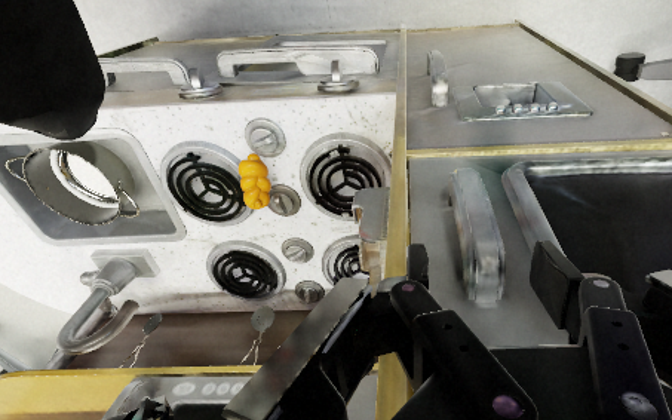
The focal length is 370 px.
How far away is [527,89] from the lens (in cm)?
46.7

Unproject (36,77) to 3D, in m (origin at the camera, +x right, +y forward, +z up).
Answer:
(-0.023, 0.037, 0.010)

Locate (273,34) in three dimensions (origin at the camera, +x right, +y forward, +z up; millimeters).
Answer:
(-130, 1025, 414)

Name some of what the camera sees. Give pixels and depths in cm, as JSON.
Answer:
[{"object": "silver pot", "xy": [80, 166], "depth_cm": 70.0}, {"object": "orange toy", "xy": [249, 183], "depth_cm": 54.5}, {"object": "faucet", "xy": [70, 331], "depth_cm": 57.1}]

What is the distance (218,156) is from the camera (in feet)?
1.822

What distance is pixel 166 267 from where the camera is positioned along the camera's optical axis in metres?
0.704

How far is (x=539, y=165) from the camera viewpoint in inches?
10.20

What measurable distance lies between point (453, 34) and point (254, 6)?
477mm

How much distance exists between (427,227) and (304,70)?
0.457 m

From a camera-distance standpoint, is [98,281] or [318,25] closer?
[98,281]

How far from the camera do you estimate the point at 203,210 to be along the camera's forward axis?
1.977 feet

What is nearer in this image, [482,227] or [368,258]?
[482,227]

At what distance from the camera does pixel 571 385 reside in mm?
71

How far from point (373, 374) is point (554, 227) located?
11.01 inches

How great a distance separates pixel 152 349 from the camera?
69.7cm

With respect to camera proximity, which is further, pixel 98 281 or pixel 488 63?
pixel 98 281

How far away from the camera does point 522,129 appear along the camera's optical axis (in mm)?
351

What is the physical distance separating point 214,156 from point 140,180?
20.4cm
